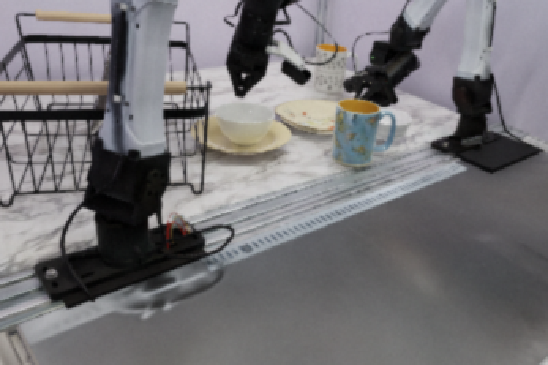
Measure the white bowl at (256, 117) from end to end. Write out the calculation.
Real size ~ 9.9 cm
Opposite edges: (219, 124), (271, 124)
Apparent size = 271 - 219 = 52 px
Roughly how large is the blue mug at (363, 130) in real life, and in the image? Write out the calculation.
Real size ~ 13.5 cm
Opposite edges: (360, 167), (367, 101)
Apparent size = sqrt((367 - 360)**2 + (167 - 101)**2) = 66 px
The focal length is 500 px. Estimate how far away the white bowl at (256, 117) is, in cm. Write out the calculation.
Distance from the camera = focal length * real size / apparent size = 500 * 9.9 / 52 = 95.2 cm
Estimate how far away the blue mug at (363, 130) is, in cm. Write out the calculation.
Distance from the camera = focal length * real size / apparent size = 500 * 13.5 / 66 = 102.3 cm
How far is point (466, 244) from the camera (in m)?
0.798
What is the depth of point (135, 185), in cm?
58.8
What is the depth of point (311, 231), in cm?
77.6
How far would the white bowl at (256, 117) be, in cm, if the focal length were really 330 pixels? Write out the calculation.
Distance from the camera = focal length * real size / apparent size = 330 * 9.9 / 52 = 62.8 cm
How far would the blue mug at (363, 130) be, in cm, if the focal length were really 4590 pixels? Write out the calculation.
Distance from the camera = focal length * real size / apparent size = 4590 * 13.5 / 66 = 938.9 cm
